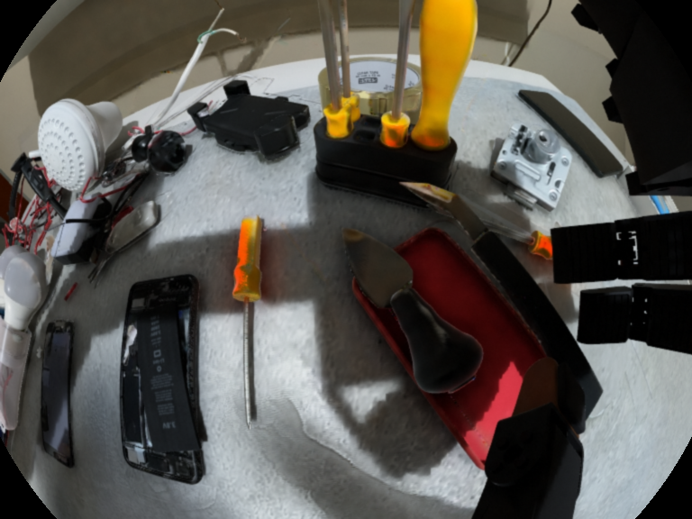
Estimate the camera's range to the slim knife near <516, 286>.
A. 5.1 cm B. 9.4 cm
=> B
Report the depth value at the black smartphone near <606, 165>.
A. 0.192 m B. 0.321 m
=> A
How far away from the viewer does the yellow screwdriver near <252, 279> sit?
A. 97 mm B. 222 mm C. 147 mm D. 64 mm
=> C
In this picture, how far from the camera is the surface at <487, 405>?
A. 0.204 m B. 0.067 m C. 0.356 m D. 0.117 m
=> D
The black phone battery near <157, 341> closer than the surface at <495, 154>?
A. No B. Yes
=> B
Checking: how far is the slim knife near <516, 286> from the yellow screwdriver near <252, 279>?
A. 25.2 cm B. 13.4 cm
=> B
